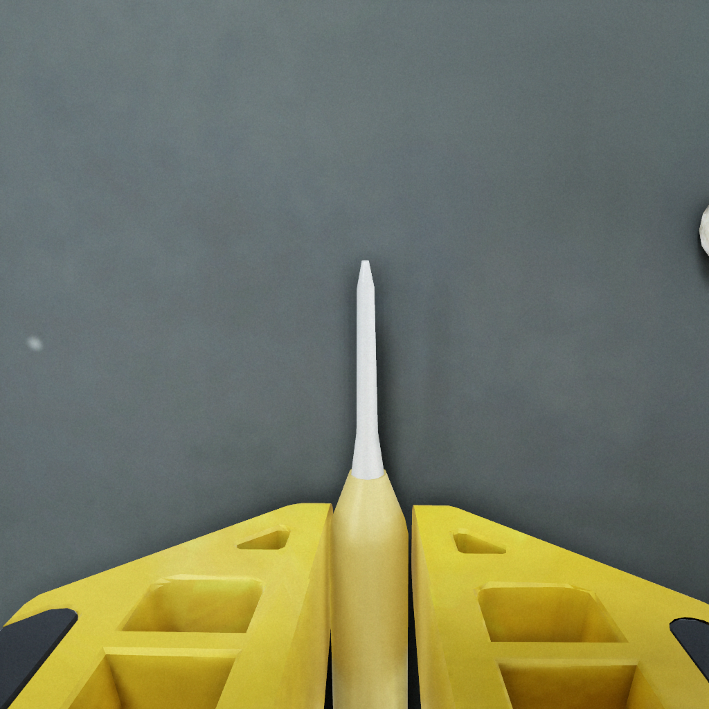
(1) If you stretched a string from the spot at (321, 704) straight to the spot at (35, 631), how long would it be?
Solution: About 3.8 cm
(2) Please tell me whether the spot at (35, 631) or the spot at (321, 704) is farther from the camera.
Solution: The spot at (321, 704)
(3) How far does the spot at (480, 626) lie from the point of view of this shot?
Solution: About 6.7 cm
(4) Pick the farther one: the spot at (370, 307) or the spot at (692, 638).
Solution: The spot at (370, 307)
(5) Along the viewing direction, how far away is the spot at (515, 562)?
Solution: About 7.9 cm
